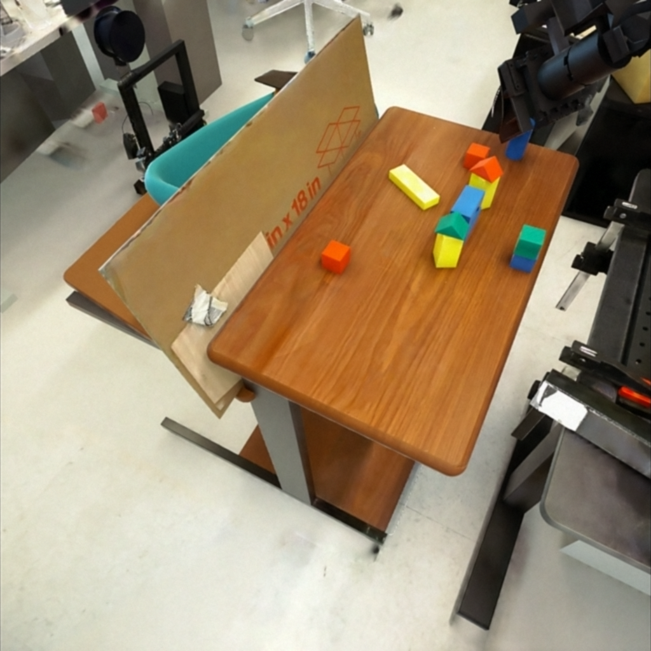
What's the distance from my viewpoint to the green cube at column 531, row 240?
652 mm.
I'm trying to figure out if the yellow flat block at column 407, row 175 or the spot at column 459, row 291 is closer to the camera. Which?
The spot at column 459, row 291.
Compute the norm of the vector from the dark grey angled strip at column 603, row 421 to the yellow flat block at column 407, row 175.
457 mm.
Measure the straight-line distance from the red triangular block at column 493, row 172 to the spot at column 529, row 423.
360 mm.
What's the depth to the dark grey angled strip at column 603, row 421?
542 mm.
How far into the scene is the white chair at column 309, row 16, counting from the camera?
2395 mm.
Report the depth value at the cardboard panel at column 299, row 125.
740 mm.
